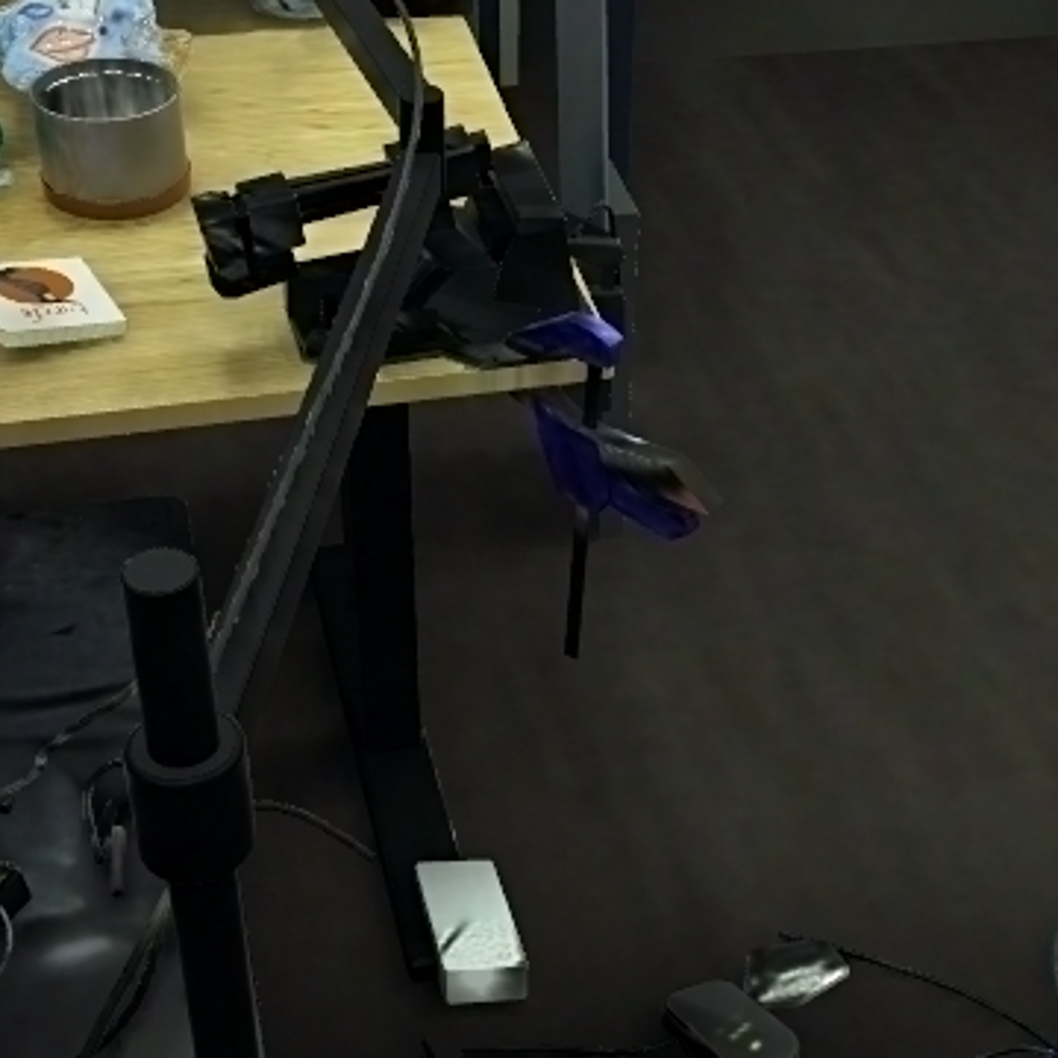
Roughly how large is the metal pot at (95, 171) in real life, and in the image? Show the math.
True span ≈ 11.2 cm
Edges: (38, 148), (184, 128)
Span in pixels = sqrt((184 - 38)^2 + (148 - 128)^2) = 147 px
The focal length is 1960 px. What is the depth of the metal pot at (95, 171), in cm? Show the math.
Distance = focal length * true span / span in pixels = 1960 * 11.2 / 147 = 149.3 cm
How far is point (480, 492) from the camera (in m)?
2.550
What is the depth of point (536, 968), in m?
1.955
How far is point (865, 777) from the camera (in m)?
2.203
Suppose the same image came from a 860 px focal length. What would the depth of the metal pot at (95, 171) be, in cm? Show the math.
Distance = focal length * true span / span in pixels = 860 * 11.2 / 147 = 65.5 cm
